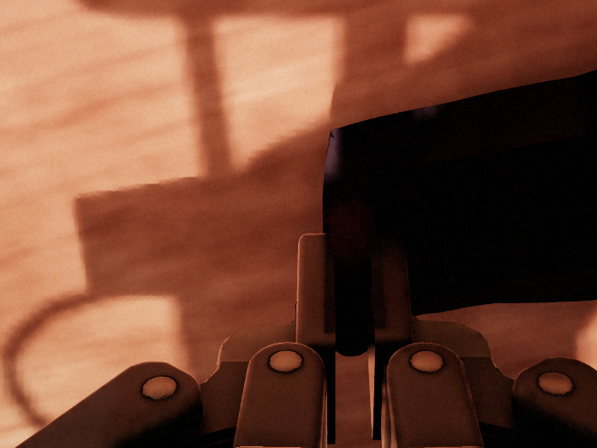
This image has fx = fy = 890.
Q: Please tell me the depth of point (x=513, y=141) as seen from the camera.
A: 6.4 inches
Q: From point (x=36, y=124), how far is point (x=513, y=141)?
A: 4.3 inches
Q: Find the distance between point (x=130, y=409) and the camera.
A: 5.0 inches
